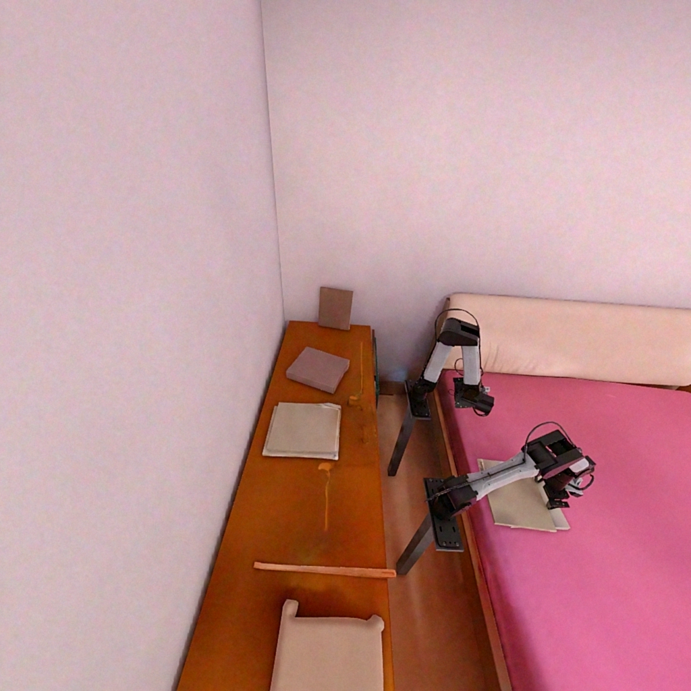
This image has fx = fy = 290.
Operator: camera to the long thin wooden stick seen at (334,569) longer than camera to the brown book seen at (338,302)?
Robot: No.
Operator: camera to the pink box seen at (324,368) longer than camera to the surface at (247,394)?
Robot: Yes.
Operator: camera to the surface at (58,309) longer than camera to the surface at (127,613)?
Robot: No.
Operator: camera to the surface at (567,140) longer than camera to the surface at (191,461)?
Robot: Yes.
